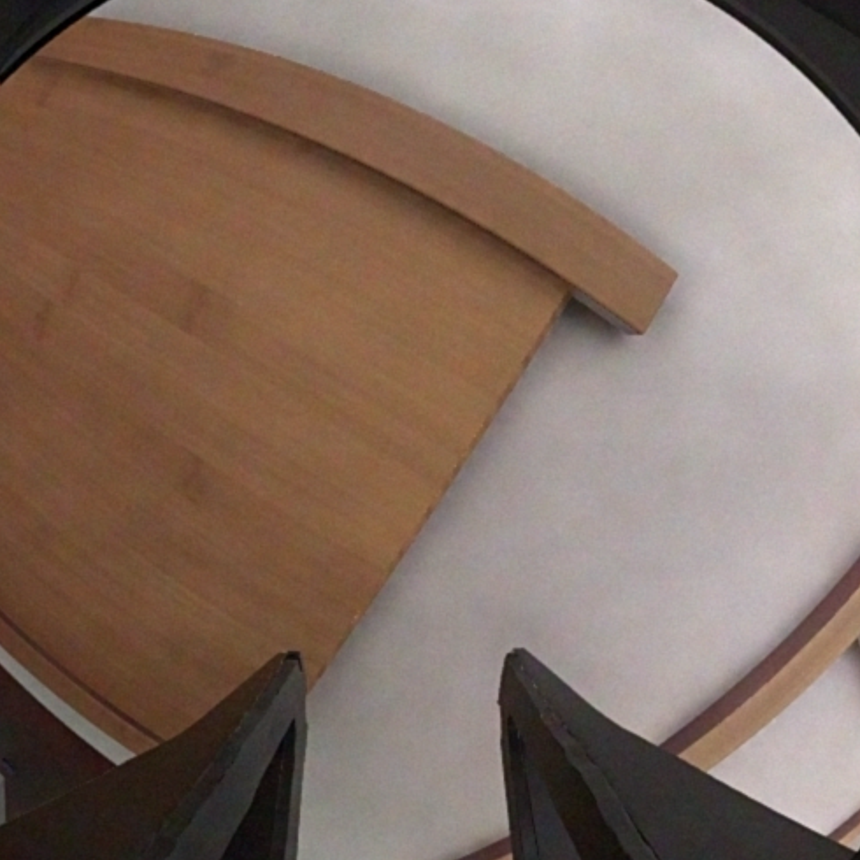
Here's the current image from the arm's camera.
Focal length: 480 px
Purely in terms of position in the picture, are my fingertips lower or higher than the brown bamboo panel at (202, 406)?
Lower

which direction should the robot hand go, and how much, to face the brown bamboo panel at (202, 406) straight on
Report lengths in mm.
48 millimetres left, then 47 millimetres up

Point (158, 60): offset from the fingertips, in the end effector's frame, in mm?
64 millimetres left, then 143 millimetres up, then 48 millimetres forward

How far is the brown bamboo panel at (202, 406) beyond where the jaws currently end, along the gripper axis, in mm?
37 millimetres

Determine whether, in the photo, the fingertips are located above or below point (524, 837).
Above

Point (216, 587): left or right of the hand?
Left

